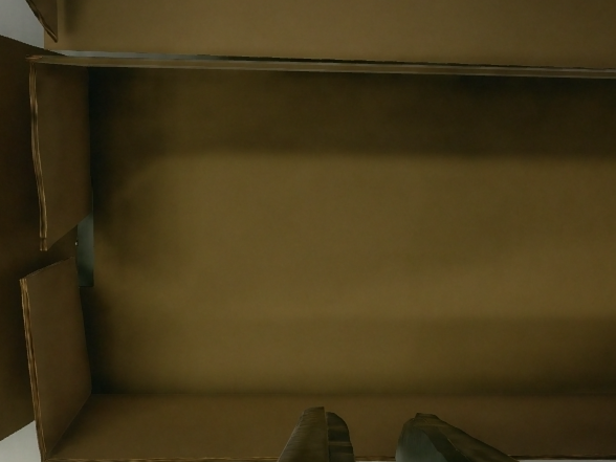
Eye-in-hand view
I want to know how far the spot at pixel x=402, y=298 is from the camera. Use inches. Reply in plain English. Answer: The camera's distance to the spot at pixel x=402, y=298 comes out to 7.9 inches.
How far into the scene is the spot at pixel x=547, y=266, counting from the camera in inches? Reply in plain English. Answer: Relative to the camera, the spot at pixel x=547, y=266 sits at a depth of 8.0 inches.
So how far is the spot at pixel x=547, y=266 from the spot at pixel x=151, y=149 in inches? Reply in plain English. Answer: Measured point to point, the spot at pixel x=547, y=266 and the spot at pixel x=151, y=149 are 4.5 inches apart.
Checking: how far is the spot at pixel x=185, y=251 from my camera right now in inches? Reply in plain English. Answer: Looking through the camera, the spot at pixel x=185, y=251 is about 7.6 inches away.
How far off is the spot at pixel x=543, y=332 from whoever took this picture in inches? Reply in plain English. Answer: The distance between the lens and the spot at pixel x=543, y=332 is 8.1 inches.
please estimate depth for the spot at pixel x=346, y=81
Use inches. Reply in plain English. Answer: In camera coordinates, the spot at pixel x=346, y=81 has a depth of 7.6 inches.
